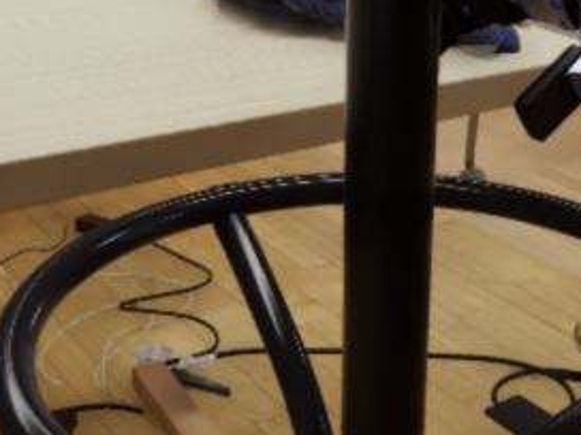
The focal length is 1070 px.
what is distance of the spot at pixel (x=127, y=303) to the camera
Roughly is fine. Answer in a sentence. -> It's roughly 189 cm from the lens.
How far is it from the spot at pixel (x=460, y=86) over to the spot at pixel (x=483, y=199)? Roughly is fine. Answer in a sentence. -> That's roughly 17 cm.
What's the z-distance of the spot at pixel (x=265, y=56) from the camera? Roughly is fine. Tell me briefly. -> Around 78 cm.
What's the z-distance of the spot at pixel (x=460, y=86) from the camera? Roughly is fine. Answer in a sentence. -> That's 73 cm.
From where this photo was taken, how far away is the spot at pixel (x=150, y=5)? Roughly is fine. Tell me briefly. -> 92 cm from the camera.
